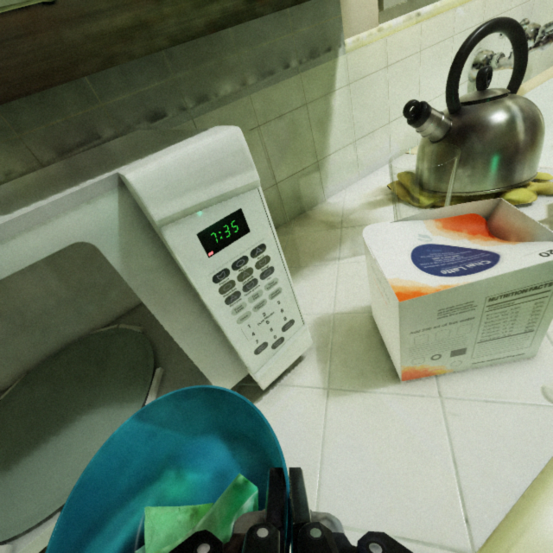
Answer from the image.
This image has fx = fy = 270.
Question: Could you work out the distance between the kettle near column 484, row 143 and the white box near column 430, row 260?
Answer: 31.2cm

Question: Could you work out the distance between point column 447, row 466 and point column 266, row 62?
Answer: 58.4cm

Question: Could you work out the distance between point column 317, row 41 and point column 330, row 478?
Answer: 64.1cm

Question: Could you work out the distance between point column 34, row 549 and point column 6, row 537?
Answer: 2.5cm

